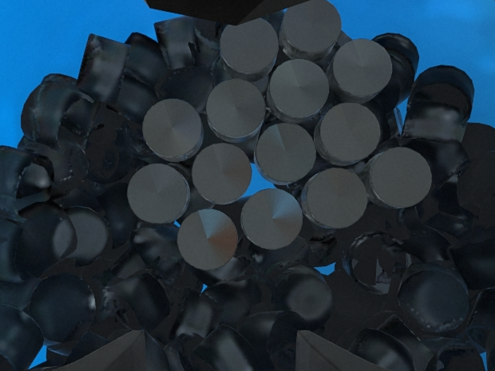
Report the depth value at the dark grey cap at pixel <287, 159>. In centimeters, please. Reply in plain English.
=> In this image, the depth of the dark grey cap at pixel <287, 159> is roughly 24.5 cm.
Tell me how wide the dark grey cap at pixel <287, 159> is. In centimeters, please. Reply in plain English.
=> The span of the dark grey cap at pixel <287, 159> from edge to edge is 3.0 cm.
